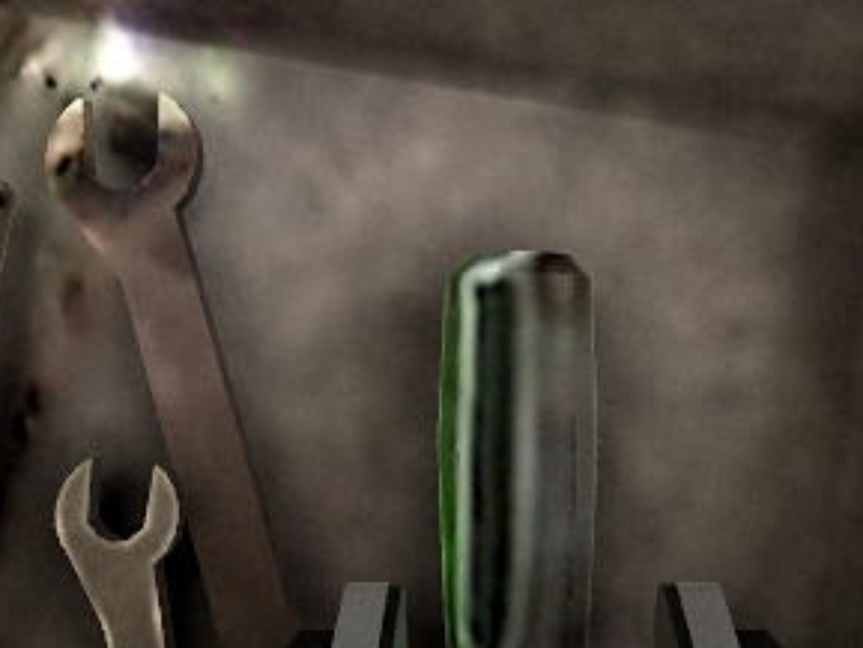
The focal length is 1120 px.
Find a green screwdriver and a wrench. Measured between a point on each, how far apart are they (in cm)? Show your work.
Green screwdriver: pixel (491, 580), depth ≈ 13.6 cm
Wrench: pixel (147, 631), depth ≈ 14.6 cm
Gap in the image plane ≈ 4.6 cm
Depth gap = 14.6 − 13.6 = 1.0 cm
Straight-line distance = √(gap in the image plane² + depth gap²) = √(4.6² + 1.0²) = 4.7 cm
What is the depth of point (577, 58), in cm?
15.9
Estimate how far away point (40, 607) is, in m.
0.156
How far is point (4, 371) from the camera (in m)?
0.161
